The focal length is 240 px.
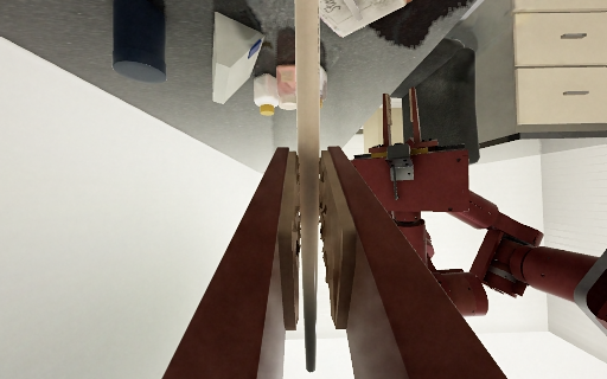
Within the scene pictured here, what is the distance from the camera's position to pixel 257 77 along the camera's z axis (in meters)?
0.444

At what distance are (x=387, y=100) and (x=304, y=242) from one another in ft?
0.929

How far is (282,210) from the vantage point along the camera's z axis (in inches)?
1.52

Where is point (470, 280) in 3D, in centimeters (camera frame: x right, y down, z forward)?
(23.4, 12.7, 33.3)

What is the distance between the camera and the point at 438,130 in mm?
1046

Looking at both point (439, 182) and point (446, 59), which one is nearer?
point (439, 182)

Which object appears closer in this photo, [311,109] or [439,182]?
[311,109]

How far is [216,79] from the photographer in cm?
32.7

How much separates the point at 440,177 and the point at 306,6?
0.924ft

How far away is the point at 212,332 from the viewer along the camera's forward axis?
2.0 centimetres

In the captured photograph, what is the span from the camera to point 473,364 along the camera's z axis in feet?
0.058

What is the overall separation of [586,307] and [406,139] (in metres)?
1.091

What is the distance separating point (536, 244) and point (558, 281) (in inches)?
5.31

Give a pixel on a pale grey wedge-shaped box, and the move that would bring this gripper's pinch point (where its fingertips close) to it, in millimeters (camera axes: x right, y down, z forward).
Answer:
(238, 46), offset (-85, -182, 231)

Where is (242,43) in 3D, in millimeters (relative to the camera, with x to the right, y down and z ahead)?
(-79, -190, 307)

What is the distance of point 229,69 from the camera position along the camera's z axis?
0.300 meters

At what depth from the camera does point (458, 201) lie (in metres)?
0.281

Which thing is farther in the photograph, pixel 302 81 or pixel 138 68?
pixel 138 68

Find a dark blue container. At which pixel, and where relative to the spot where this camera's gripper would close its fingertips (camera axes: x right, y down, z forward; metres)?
(132, 21), offset (-0.189, -0.182, 0.187)

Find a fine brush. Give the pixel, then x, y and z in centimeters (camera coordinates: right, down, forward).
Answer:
(308, 114), at (0.1, -2.0, 6.3)
